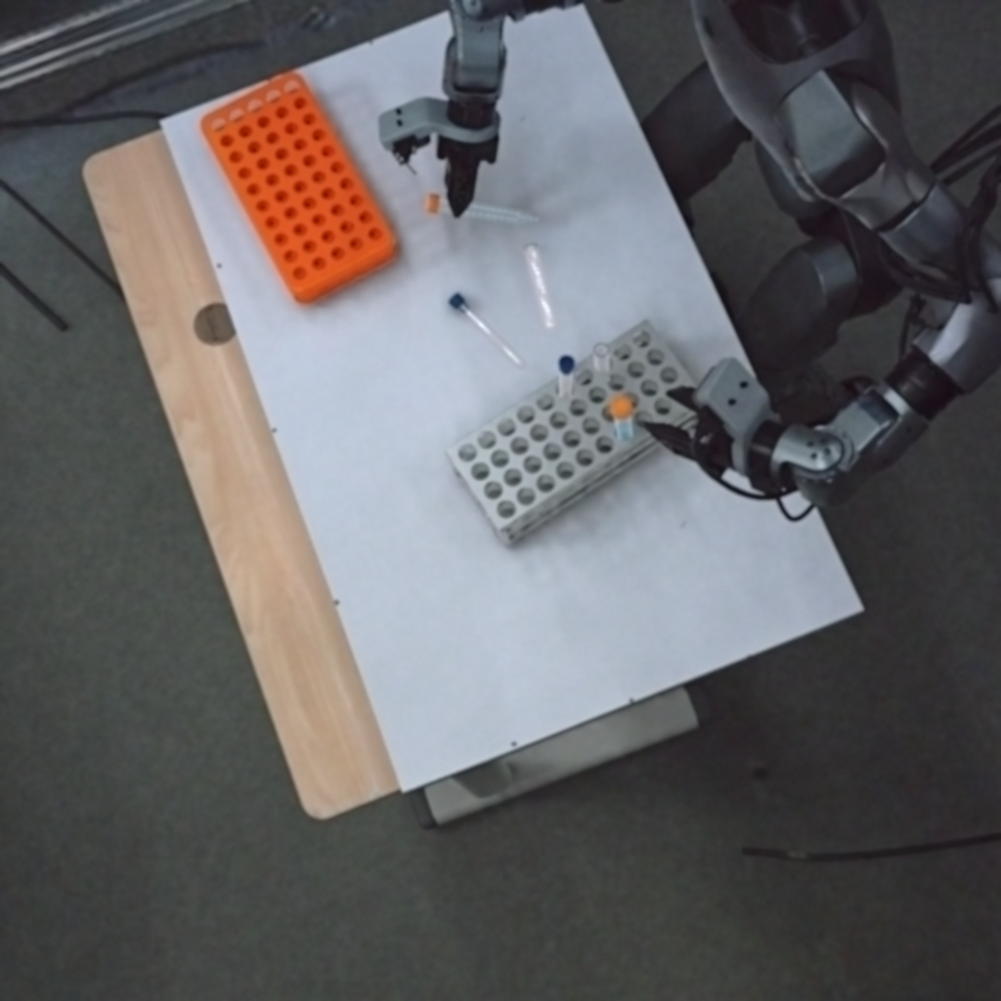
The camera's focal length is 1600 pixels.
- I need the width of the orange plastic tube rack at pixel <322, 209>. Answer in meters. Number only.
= 0.12
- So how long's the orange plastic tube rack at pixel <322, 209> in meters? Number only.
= 0.24
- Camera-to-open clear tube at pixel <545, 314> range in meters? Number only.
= 1.68
